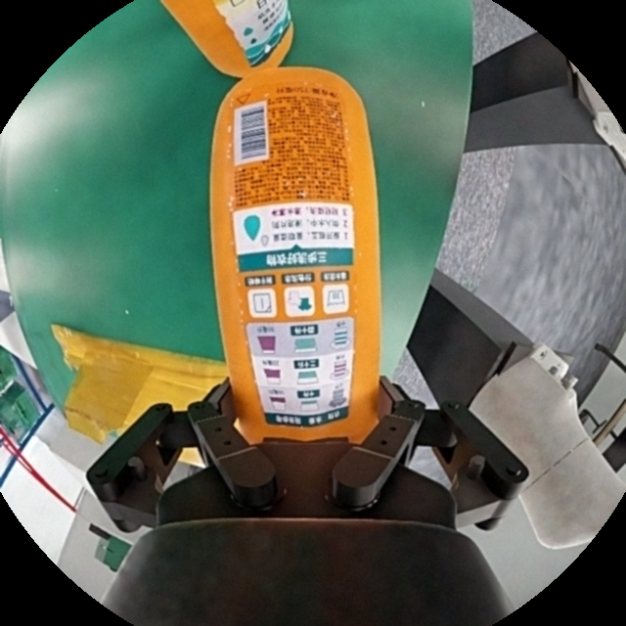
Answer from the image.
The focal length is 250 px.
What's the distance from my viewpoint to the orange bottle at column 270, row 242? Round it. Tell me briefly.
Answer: Approximately 9 centimetres.
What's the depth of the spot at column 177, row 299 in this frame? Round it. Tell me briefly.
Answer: About 27 centimetres.
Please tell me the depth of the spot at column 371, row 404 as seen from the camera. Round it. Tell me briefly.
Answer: Somewhere near 12 centimetres.
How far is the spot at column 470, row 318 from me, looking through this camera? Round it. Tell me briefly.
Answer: Its depth is about 31 centimetres.
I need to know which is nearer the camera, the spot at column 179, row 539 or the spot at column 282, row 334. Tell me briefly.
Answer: Looks like the spot at column 179, row 539.
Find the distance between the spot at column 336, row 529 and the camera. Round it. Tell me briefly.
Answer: I'd estimate 2 centimetres.
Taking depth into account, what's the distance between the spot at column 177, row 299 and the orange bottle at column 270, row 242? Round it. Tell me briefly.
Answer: approx 23 centimetres
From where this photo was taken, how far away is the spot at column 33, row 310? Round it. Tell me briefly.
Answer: Close to 27 centimetres.
